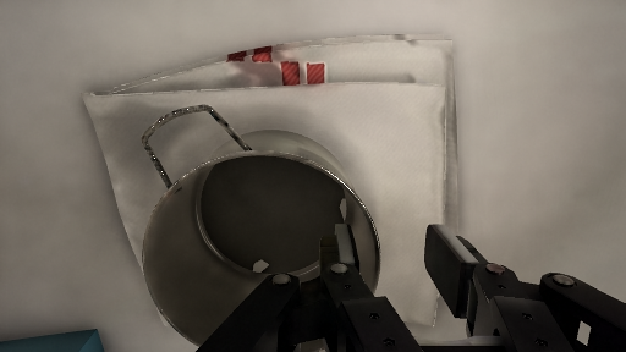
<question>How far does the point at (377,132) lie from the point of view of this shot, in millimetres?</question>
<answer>196mm.</answer>
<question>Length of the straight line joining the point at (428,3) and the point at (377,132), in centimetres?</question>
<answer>7.2cm.</answer>
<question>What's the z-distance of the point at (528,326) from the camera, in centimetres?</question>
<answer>8.8cm.</answer>
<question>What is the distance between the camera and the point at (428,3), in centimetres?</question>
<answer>19.4cm.</answer>
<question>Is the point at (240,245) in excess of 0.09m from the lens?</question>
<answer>Yes.</answer>
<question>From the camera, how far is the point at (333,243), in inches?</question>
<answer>5.9in.</answer>
